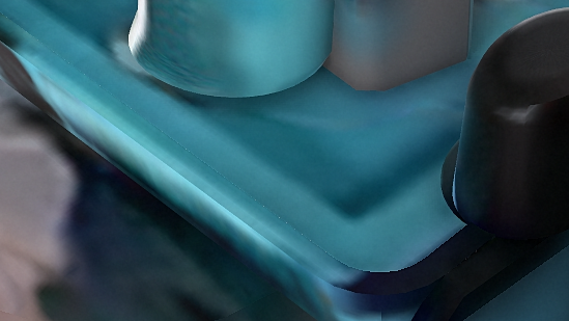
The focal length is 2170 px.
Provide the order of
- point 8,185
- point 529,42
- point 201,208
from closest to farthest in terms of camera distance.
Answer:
point 529,42, point 201,208, point 8,185

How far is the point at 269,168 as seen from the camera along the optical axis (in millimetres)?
620

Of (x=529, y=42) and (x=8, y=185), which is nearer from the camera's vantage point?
(x=529, y=42)

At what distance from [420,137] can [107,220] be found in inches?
3.82

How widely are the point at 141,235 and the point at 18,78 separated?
65 mm

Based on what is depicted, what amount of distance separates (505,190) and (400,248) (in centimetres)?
3.7

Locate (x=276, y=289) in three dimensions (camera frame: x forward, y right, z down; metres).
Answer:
(0.641, -0.002, 0.038)

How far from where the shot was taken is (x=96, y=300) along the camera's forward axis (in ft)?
2.072

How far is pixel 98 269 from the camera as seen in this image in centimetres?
63.6

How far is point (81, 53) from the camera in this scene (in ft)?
2.166

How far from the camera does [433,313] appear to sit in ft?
1.895

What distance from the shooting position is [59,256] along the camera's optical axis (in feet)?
2.097

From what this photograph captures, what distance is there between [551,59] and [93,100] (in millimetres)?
142

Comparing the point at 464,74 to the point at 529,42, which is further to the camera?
the point at 464,74

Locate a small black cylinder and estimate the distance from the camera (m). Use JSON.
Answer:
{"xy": [531, 113], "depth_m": 0.557}

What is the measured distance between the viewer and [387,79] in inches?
25.08

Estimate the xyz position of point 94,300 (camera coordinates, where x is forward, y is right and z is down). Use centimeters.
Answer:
(63.2, -5.5, 4.1)

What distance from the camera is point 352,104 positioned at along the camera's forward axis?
638 mm
